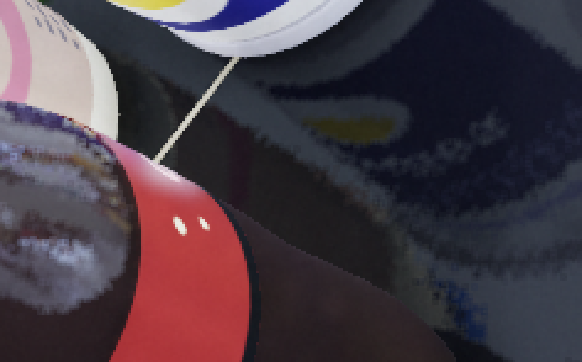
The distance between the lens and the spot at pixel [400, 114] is 19 in.
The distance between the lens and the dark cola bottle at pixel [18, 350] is 14 in.
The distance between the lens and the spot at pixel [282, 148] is 20 in.
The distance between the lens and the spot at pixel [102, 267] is 15 in.
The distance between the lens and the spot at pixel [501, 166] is 19 in.
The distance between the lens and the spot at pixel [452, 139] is 19 in.
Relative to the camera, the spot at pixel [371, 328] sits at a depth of 17 in.
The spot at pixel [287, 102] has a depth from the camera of 20 in.
